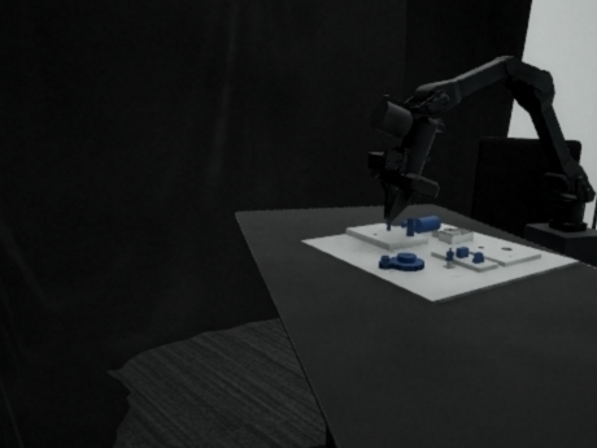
- For the point at column 497, row 226 and the white task board located at column 360, row 252, how much farther from the camera is the first in metres? Answer in JSON.
- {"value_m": 1.24}
- For the point at column 527, row 149 and the point at column 410, row 100, how much farther from the camera is the first in metres? Answer in JSON.
- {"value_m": 1.12}
- For the point at column 219, row 348 and the point at column 378, row 314, how much farther from the camera is the first in metres? Answer in JSON.
- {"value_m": 1.47}
- Need the closer of the point at column 175, row 342 and the point at column 511, row 365 to the camera. Answer in JSON.
- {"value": "point at column 511, row 365"}
- I'm wondering how far the point at column 175, row 342 is from the white task board located at column 360, row 252. [metres] Answer in JSON.
- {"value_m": 1.51}
